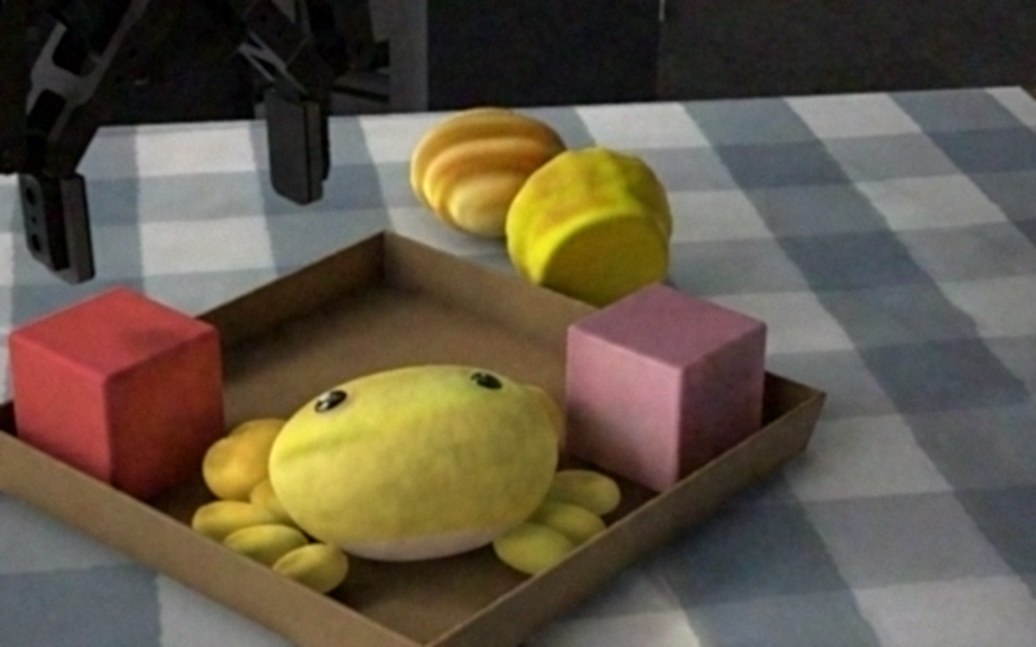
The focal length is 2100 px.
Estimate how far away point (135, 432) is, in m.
0.68
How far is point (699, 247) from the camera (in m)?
0.89
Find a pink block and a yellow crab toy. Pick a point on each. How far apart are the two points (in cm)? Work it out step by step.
Pink block: pixel (652, 419), depth ≈ 69.1 cm
Yellow crab toy: pixel (488, 445), depth ≈ 63.8 cm
Difference across the image ≈ 5.3 cm
Depth difference = 69.1 - 63.8 = 5.3 cm
Distance = sqrt(difference across the image^2 + depth difference^2) = sqrt(5.3^2 + 5.3^2) = 7.5 cm
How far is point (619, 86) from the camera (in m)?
1.26
